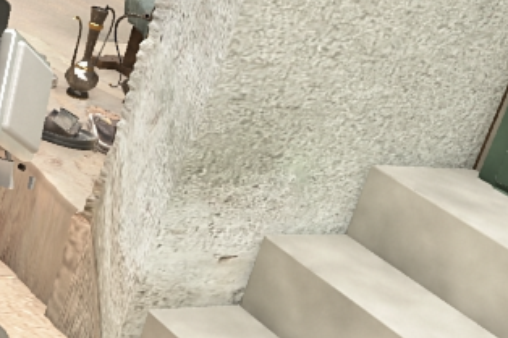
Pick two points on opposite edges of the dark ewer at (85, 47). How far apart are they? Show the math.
Physical size: about 28.9 cm
Opposite edges: (72, 97), (97, 6)
Size in the image = sqrt((97 - 72)^2 + (97 - 6)^2) = 94 px
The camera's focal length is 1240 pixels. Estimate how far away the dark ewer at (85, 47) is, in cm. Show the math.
Depth = focal length * physical size / size in the image = 1240 * 28.9 / 94 = 381.2 cm
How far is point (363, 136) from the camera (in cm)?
294.8
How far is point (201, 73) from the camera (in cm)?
262.5
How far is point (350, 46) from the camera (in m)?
2.772
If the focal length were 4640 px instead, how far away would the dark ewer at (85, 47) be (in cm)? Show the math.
Depth = focal length * physical size / size in the image = 4640 * 28.9 / 94 = 1426.6 cm
